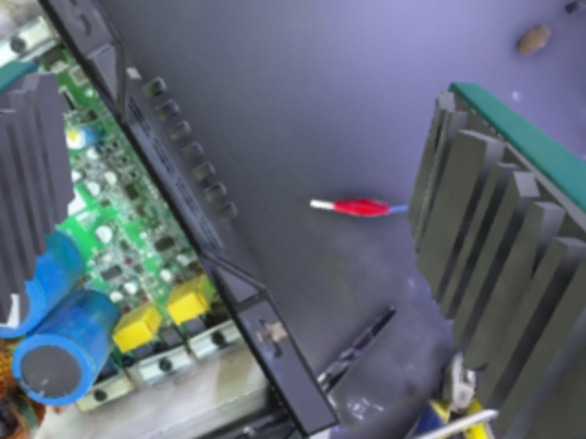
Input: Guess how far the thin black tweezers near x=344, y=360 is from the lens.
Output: 25.4 centimeters
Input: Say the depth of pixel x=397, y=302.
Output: 25.1 centimeters
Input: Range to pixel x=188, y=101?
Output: 21.8 centimeters
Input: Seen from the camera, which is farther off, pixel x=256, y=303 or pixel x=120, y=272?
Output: pixel x=120, y=272
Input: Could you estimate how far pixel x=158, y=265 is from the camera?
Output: 22.2 centimeters
